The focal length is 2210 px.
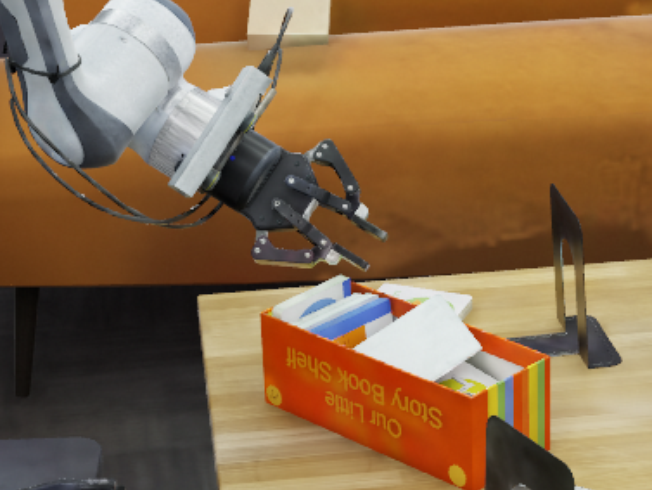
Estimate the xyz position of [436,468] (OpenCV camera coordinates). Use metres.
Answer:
(0.098, 0.197, 1.967)

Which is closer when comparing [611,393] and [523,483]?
[523,483]

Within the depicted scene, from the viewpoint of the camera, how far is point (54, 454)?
2.052 metres

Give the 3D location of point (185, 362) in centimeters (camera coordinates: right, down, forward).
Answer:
(-24.2, 20.3, 385.8)

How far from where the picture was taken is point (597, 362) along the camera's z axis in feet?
7.092

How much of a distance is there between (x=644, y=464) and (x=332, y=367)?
29.5 centimetres

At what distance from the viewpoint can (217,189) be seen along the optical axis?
2.093m

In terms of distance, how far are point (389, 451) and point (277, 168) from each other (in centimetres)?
29.4

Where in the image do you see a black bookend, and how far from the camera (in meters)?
(545,468), 1.699 meters

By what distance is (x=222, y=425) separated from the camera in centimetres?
208.2

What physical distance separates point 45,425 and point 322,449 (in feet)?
5.597

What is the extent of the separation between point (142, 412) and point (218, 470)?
1.705 m

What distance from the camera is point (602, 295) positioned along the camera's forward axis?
2.306 meters

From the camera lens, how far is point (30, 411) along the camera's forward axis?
146.38 inches

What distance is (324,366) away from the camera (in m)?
2.035

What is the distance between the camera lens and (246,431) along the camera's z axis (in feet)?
6.782
